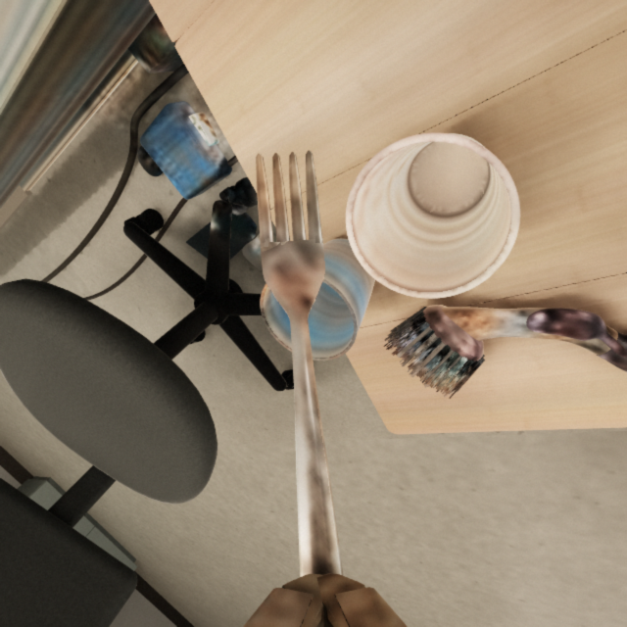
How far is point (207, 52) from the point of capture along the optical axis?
0.990 feet

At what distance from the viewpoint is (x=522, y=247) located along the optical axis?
0.285 meters

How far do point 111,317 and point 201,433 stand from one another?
212mm

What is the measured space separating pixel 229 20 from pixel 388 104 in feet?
0.447

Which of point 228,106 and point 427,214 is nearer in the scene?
point 427,214

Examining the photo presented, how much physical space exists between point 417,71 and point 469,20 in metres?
0.038

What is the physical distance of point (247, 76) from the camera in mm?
299

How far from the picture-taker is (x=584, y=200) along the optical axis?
25.4cm

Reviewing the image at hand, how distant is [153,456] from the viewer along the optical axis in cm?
63.1

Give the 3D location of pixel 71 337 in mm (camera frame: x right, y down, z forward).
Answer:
(-334, 33, 519)

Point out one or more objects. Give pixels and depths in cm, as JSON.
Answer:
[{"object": "white cup", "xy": [441, 247], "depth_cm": 25.5}, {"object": "office chair", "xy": [153, 445], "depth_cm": 60.6}, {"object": "dark brush", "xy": [461, 334], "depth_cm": 29.3}, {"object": "fork", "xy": [303, 272], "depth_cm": 14.7}]

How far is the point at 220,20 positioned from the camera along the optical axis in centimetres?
28.5

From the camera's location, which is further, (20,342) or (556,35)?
(20,342)

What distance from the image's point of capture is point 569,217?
0.263 metres

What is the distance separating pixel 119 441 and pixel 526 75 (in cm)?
73.5

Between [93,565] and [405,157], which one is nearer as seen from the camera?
[405,157]

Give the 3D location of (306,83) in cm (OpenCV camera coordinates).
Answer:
(-0.6, -17.4, 28.5)

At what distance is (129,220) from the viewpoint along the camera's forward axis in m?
0.986
